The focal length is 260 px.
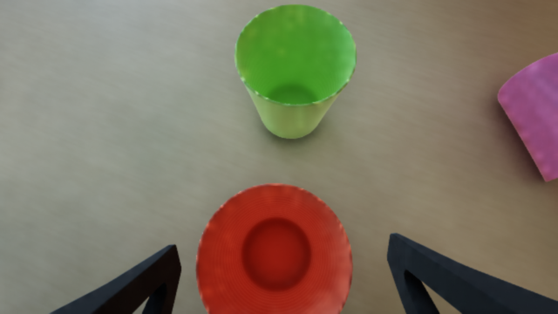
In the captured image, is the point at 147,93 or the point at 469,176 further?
the point at 147,93

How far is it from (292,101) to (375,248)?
146mm

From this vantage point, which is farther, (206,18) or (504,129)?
(206,18)

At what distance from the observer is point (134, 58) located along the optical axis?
0.269 m

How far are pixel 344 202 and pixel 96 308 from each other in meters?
0.189

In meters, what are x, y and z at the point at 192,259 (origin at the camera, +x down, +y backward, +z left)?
(0.082, -0.211, 0.069)

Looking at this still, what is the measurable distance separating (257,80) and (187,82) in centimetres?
8.5

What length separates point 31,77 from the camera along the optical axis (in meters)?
0.263

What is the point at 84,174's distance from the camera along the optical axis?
0.763 ft

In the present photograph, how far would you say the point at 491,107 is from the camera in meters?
0.251

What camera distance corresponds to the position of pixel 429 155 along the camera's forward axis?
237mm

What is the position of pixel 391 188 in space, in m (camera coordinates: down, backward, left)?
(0.027, -0.228, -0.097)

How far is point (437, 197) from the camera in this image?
0.739 ft

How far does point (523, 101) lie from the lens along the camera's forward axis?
8.37 inches

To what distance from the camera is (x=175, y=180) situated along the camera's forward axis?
231mm

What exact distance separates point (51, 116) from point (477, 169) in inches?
15.47

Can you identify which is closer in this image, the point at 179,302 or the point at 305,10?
the point at 305,10
